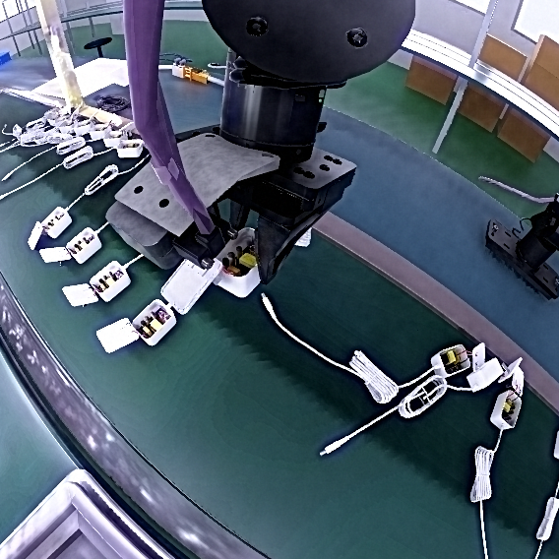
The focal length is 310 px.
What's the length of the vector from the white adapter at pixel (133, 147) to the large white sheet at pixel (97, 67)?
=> 85.5 cm
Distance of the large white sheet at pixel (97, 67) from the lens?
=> 92.3 cm
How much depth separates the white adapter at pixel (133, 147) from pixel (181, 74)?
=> 23.8 cm
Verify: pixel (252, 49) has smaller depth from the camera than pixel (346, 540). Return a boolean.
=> true
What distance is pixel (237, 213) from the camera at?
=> 23.5 cm
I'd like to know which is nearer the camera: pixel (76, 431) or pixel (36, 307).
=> pixel (76, 431)
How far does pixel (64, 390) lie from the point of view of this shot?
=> 29.7 cm
